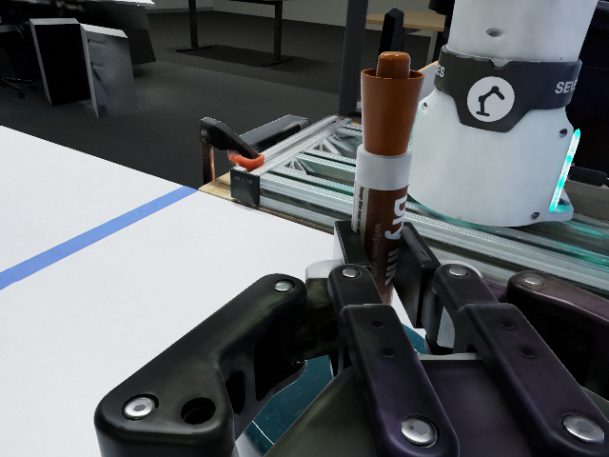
Can you tell how far point <389, 114> is from the camera? (Unit: centimeters)
About 12.9 cm.

Can you tell how far point <429, 281> is from the camera? (Unit: centimeters)
About 12.9 cm.

Can you tell how far point <529, 449> is from the camera? (Unit: centimeters)
About 7.2 cm.

Can you tell how far point <461, 447> is from the camera? (Unit: centimeters)
About 7.3 cm.

Can you tell how far point <172, 311> is from the camera? (Unit: centimeters)
About 35.0 cm.

Can you tell how far point <338, 307> is from the camera? (Unit: centimeters)
About 10.6 cm.

What is the Euclidean distance between point <429, 281> and point <172, 311>? (Unit: centimeters)
The distance is about 26.6 cm.

